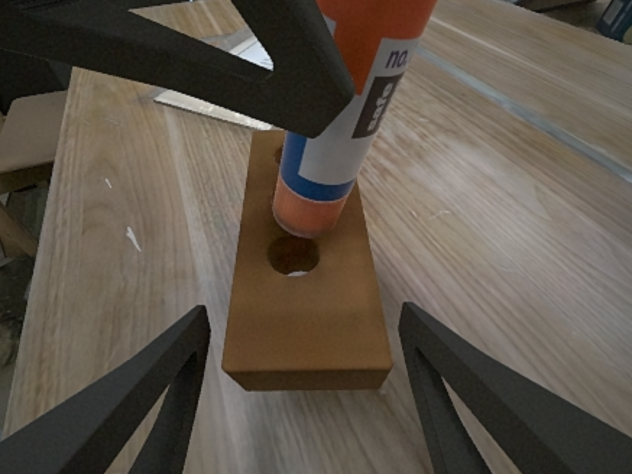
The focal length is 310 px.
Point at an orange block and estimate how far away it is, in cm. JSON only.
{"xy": [316, 343], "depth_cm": 9.2}
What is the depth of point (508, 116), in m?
0.324
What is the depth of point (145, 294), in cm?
20.2
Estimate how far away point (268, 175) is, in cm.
13.9
